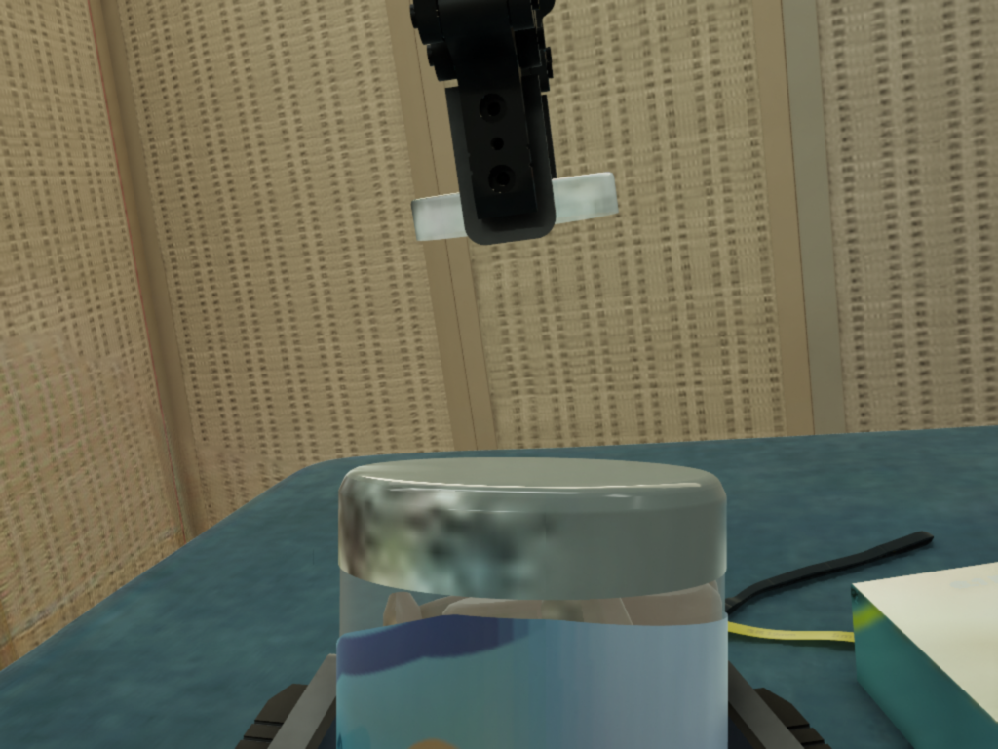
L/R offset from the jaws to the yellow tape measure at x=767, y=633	right by 129 mm
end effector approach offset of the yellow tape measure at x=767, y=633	305 mm
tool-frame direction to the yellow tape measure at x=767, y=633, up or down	down
